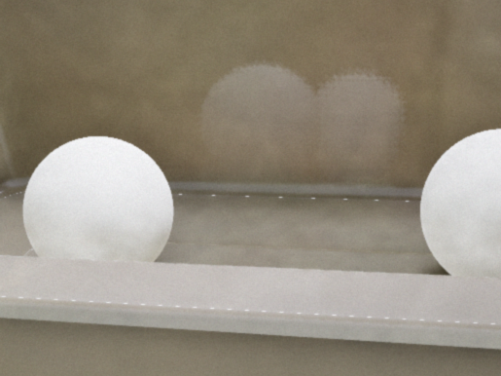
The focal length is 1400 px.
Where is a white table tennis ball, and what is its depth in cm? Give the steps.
Location: (74, 220)
Opposite edges: (25, 194), (173, 201)
Span in the image = √((173 - 25)² + (201 - 194)²) = 148 px
Real span ≈ 3.9 cm
Distance from the camera = focal length × real span / span in the image = 1400 × 3.9 / 148 = 36.9 cm
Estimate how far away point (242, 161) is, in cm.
42.2
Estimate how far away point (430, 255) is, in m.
0.372
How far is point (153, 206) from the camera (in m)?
0.367
